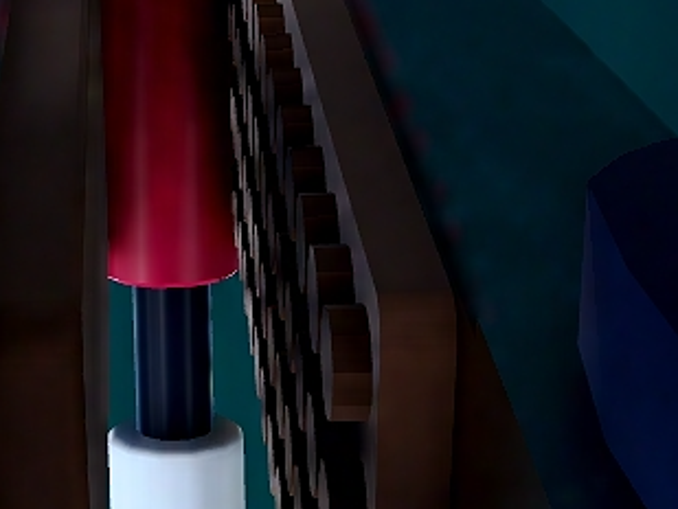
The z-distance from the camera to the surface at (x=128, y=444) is ten centimetres.
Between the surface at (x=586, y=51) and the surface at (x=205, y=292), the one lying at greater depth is the surface at (x=205, y=292).
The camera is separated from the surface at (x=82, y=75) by six centimetres.
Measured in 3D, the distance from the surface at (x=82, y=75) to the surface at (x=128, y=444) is four centimetres.
